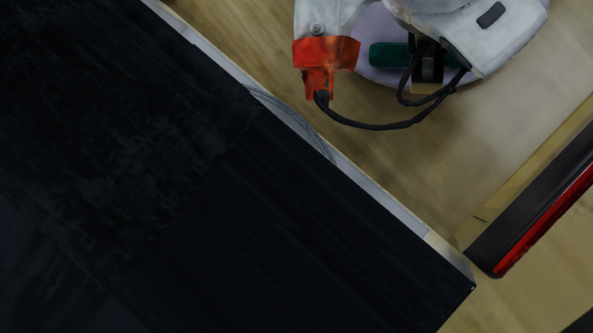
In the comparison between the spot at pixel (122, 154) and the spot at pixel (570, 273), the closer to the camera is the spot at pixel (122, 154).
In camera coordinates, the spot at pixel (137, 210) has a depth of 49.2cm.
In this image, the depth of the spot at pixel (423, 248) is roughly 45.8cm.
Straight-line distance, the spot at pixel (423, 248) to the spot at pixel (46, 218): 24.2cm.
By my estimate, the spot at pixel (305, 265) is 47.0cm from the camera.
